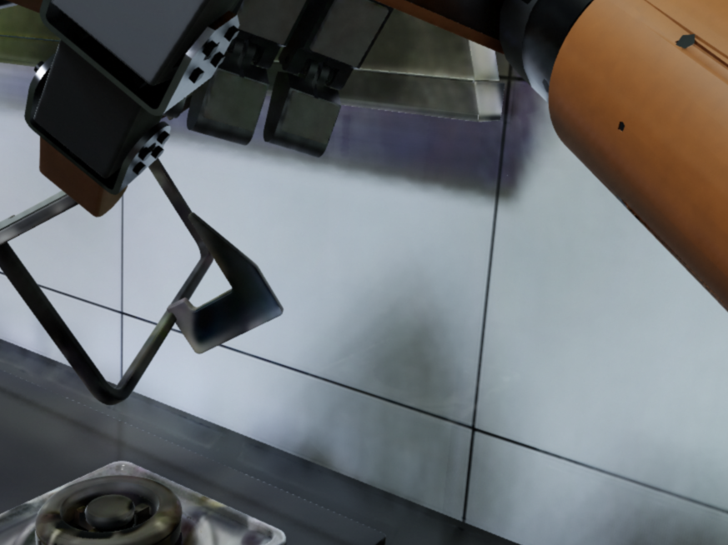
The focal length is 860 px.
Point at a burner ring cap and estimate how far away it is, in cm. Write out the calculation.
Position in the image: (47, 520)
Endpoints: (35, 523), (181, 507)
Span in the image = √((181 - 35)² + (523 - 507)²) = 147 px
True span ≈ 10.6 cm
Depth = focal length · true span / span in the image = 860 · 10.6 / 147 = 62.0 cm
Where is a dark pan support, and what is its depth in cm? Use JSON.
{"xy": [229, 317], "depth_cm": 44.8}
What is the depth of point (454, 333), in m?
0.744
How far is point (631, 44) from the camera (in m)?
0.166
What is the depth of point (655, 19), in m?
0.165
